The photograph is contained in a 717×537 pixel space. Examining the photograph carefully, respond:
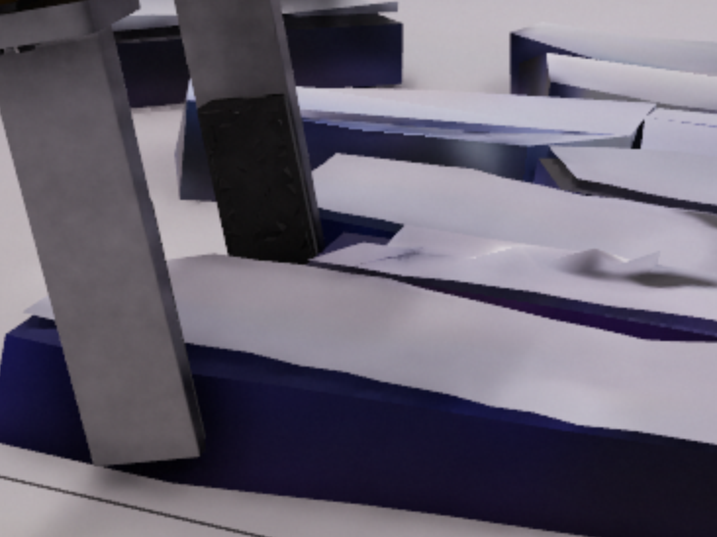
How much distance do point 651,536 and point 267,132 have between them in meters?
0.145

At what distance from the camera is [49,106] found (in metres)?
0.399

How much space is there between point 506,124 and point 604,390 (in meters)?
0.206

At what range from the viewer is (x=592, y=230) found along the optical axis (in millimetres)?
533

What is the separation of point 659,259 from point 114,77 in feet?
0.557

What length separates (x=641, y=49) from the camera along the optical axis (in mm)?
750

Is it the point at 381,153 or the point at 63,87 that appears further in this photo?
the point at 381,153

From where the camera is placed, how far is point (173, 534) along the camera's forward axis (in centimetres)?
40.5

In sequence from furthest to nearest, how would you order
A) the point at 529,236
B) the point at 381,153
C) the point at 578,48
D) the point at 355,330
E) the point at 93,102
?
the point at 578,48, the point at 381,153, the point at 529,236, the point at 355,330, the point at 93,102

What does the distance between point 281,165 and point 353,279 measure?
3.6 centimetres

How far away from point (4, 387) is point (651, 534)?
13.7cm

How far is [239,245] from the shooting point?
1.674ft

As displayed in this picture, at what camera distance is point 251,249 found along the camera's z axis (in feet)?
1.672

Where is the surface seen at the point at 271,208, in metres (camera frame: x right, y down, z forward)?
(-0.021, -0.014, 0.505)

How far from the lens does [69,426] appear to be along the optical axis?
0.434 m

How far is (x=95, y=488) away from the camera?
16.63 inches

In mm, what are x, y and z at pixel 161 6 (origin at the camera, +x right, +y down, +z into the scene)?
(-70, -93, 751)

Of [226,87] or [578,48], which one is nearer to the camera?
[226,87]

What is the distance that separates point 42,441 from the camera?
1.433 ft

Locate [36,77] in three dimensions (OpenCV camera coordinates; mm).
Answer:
(-61, -36, 398)

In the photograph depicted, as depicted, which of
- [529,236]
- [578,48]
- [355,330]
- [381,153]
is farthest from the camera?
[578,48]

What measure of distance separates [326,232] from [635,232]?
7.9 centimetres

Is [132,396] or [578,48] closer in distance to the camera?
[132,396]
